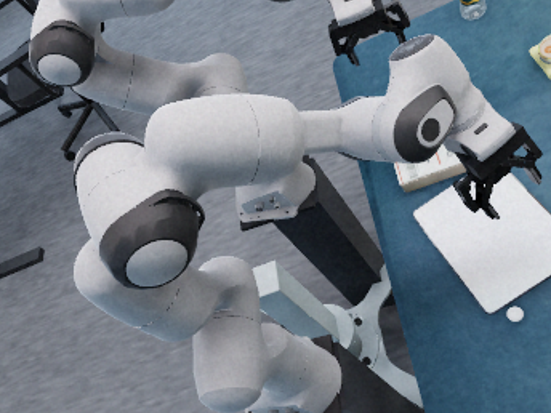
Prompt: In this image, which is closer: the point at [502, 248] or the point at [257, 96]? Answer in a sentence.
Response: Between the point at [502, 248] and the point at [257, 96], the lens is nearest to the point at [257, 96].

Prompt: Find the distance between the point at [362, 236] and the camera. Answer in a sentence.
Response: From the look of it, the point at [362, 236] is 1740 mm from the camera.

Prompt: Of the two, the point at [351, 221] and the point at [343, 397], which one is farther back? Answer in a sentence.
Response: Between the point at [351, 221] and the point at [343, 397], the one lying at greater depth is the point at [351, 221].

Prompt: In this image, is the point at [452, 232] over 1800 mm away from the camera? Reply YES or NO.
Response: NO

